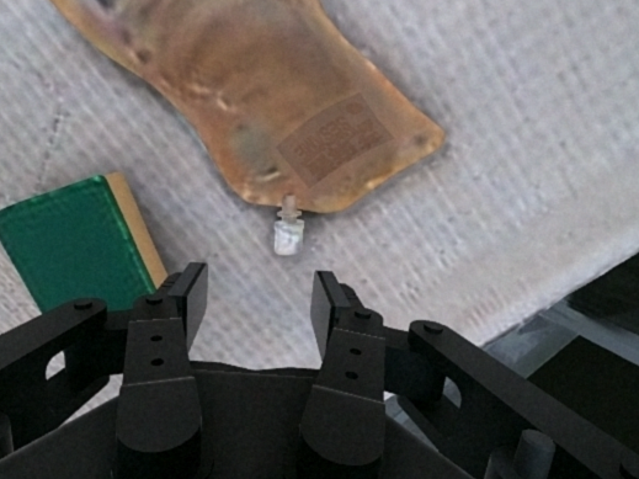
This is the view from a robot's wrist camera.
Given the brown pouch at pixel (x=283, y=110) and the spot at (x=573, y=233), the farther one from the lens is the spot at (x=573, y=233).
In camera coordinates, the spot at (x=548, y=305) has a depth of 27.0 centimetres.
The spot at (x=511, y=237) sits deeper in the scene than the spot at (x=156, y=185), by 4.5 centimetres.
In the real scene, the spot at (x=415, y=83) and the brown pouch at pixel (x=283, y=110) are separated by 8.0 centimetres, point to point.
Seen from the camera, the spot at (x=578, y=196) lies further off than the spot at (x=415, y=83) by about 3.4 centimetres.
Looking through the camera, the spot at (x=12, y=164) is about 18.9 centimetres away.
